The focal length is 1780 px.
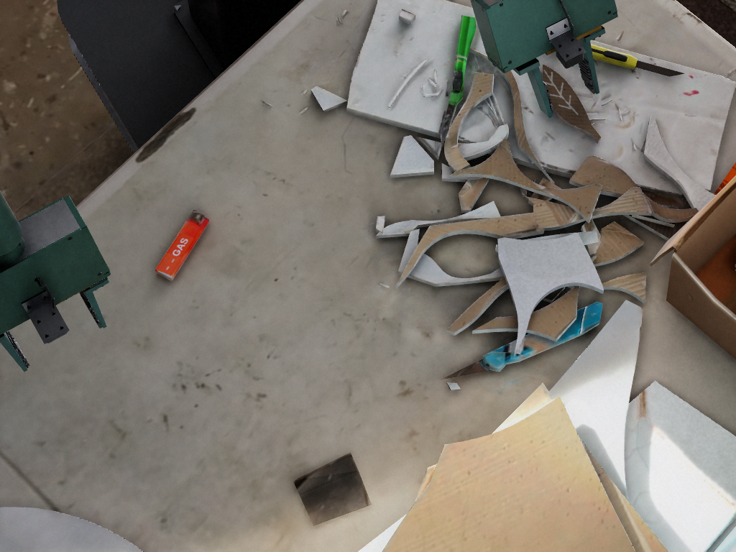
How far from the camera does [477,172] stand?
6.812ft

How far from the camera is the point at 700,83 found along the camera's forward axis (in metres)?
2.119

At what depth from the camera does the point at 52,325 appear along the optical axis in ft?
5.606

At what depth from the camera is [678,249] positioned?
1.893 metres

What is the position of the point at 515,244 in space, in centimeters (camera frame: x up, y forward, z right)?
(3.6, 204.3, 16.9)

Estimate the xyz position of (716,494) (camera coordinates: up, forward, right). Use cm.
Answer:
(-24.0, 196.6, 38.4)

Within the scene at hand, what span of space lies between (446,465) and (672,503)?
25.6 centimetres

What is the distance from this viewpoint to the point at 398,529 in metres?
1.907

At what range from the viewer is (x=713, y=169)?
2084 mm

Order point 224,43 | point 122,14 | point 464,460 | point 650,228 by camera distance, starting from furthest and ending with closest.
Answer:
point 122,14, point 224,43, point 650,228, point 464,460

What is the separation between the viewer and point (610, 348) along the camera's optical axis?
79.14 inches

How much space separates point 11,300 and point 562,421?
62.0cm

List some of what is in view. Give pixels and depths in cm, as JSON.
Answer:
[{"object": "blue craft knife", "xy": [501, 359], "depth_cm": 201.4}, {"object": "orange lighter", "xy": [175, 254], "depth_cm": 205.8}, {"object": "foam scrap", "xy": [520, 224], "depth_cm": 206.6}, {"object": "black square scrap", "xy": [344, 483], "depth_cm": 198.1}]

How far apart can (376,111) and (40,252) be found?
1.898 feet

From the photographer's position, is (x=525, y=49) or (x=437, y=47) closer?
(x=525, y=49)

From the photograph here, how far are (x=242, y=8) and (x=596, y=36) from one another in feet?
1.778

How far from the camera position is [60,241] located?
5.443 feet

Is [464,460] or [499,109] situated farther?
[499,109]
